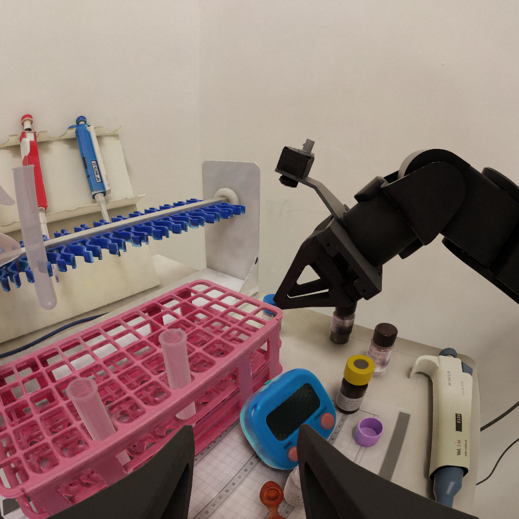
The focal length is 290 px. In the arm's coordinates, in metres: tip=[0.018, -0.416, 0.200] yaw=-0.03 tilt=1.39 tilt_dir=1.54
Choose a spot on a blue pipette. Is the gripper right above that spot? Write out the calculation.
Blue pipette: pixel (93, 177)
Where the gripper would land: (243, 514)
Error right in the picture ≈ -0.193 m
Error up in the picture ≈ 0.289 m
Picture right, in the arm's axes = (cos(yaw), sin(yaw)) = (cos(-0.03), sin(-0.03)) = (1.000, -0.030)
Picture up, in the arm's axes = (-sin(yaw), cos(yaw)) = (0.030, 1.000)
Move = error right × picture right + error up × picture up = -0.193 × (1.000, -0.030) + 0.289 × (0.030, 1.000) = (-0.184, 0.295) m
Goal = tip + move = (0.018, -0.416) + (-0.184, 0.295) = (-0.166, -0.121) m
Length of the move = √((-0.184)² + 0.295²) = 0.348 m
Lined up (within 0.02 m)? 0.348 ≥ 0.02, so no
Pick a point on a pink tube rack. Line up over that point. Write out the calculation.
Pink tube rack: pixel (21, 431)
Where the gripper would land: (243, 514)
Error right in the picture ≈ -0.154 m
Error up in the picture ≈ 0.017 m
Picture right, in the arm's axes = (cos(yaw), sin(yaw)) = (cos(-0.03), sin(-0.03)) = (1.000, -0.030)
Picture up, in the arm's axes = (-sin(yaw), cos(yaw)) = (0.030, 1.000)
Move = error right × picture right + error up × picture up = -0.154 × (1.000, -0.030) + 0.017 × (0.030, 1.000) = (-0.153, 0.022) m
Goal = tip + move = (0.018, -0.416) + (-0.153, 0.022) = (-0.135, -0.394) m
Length of the move = √((-0.153)² + 0.022²) = 0.155 m
Lined up before moving (within 0.02 m)? 0.155 ≥ 0.02, so no
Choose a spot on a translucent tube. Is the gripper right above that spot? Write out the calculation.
Translucent tube: pixel (176, 380)
Where the gripper would land: (243, 514)
Error right in the picture ≈ -0.041 m
Error up in the picture ≈ 0.061 m
Picture right, in the arm's axes = (cos(yaw), sin(yaw)) = (cos(-0.03), sin(-0.03)) = (1.000, -0.030)
Picture up, in the arm's axes = (-sin(yaw), cos(yaw)) = (0.030, 1.000)
Move = error right × picture right + error up × picture up = -0.041 × (1.000, -0.030) + 0.061 × (0.030, 1.000) = (-0.039, 0.062) m
Goal = tip + move = (0.018, -0.416) + (-0.039, 0.062) = (-0.021, -0.354) m
Length of the move = √((-0.039)² + 0.062²) = 0.073 m
Lined up (within 0.02 m)? 0.073 ≥ 0.02, so no
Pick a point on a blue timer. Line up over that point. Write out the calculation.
Blue timer: pixel (277, 416)
Where the gripper would land: (243, 514)
Error right in the picture ≈ 0.023 m
Error up in the picture ≈ 0.058 m
Picture right, in the arm's axes = (cos(yaw), sin(yaw)) = (cos(-0.03), sin(-0.03)) = (1.000, -0.030)
Picture up, in the arm's axes = (-sin(yaw), cos(yaw)) = (0.030, 1.000)
Move = error right × picture right + error up × picture up = 0.023 × (1.000, -0.030) + 0.058 × (0.030, 1.000) = (0.025, 0.057) m
Goal = tip + move = (0.018, -0.416) + (0.025, 0.057) = (0.043, -0.359) m
Length of the move = √(0.025² + 0.057²) = 0.062 m
Lined up before moving (within 0.02 m)? 0.062 ≥ 0.02, so no
